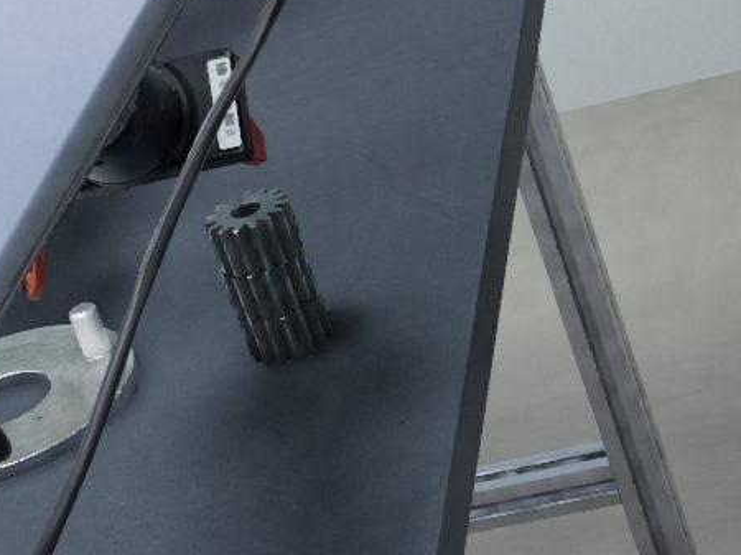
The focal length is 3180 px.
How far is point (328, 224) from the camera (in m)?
1.67
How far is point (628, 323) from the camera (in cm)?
333.3
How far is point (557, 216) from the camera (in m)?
2.50
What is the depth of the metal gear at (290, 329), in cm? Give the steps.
Real size ≈ 4.2 cm
Endpoints: (248, 348), (327, 313)
Size in the image = √((327 − 248)² + (348 − 313)²) = 86 px
Depth = focal length × real size / size in the image = 3180 × 4.2 / 86 = 155.3 cm
